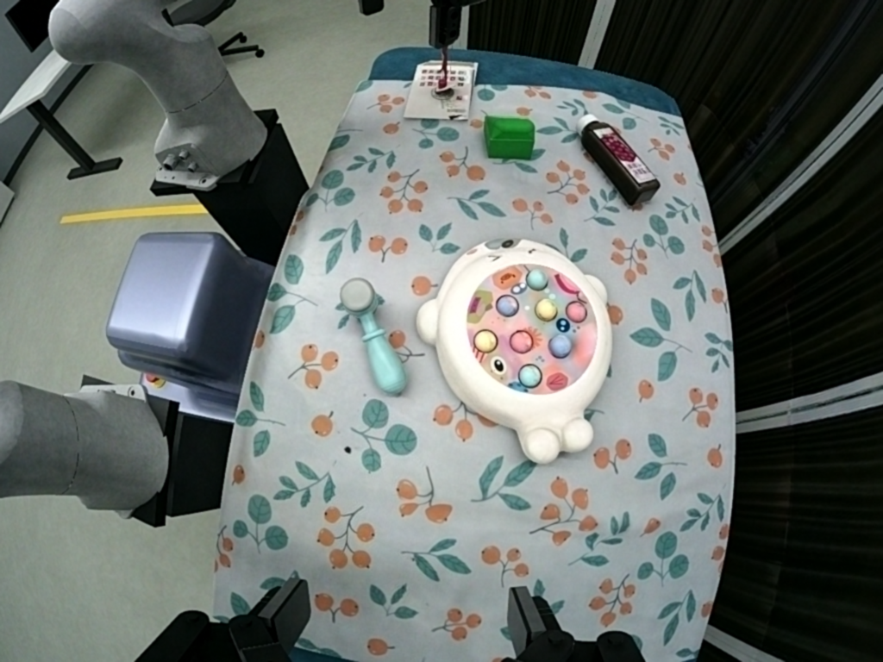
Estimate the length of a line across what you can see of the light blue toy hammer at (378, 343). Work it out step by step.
True span ≈ 12.8 cm
Edges: (350, 279), (399, 391)
Span in the image = √((399 - 350)² + (391 - 279)²) = 122 px
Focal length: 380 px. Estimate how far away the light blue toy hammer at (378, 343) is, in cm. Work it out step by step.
Distance from the camera = focal length · true span / span in the image = 380 · 12.8 / 122 = 39.9 cm
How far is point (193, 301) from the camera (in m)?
0.465
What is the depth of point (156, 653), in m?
0.060
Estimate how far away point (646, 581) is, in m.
0.351
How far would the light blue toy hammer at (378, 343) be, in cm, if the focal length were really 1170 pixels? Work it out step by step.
Distance from the camera = focal length · true span / span in the image = 1170 · 12.8 / 122 = 122.8 cm
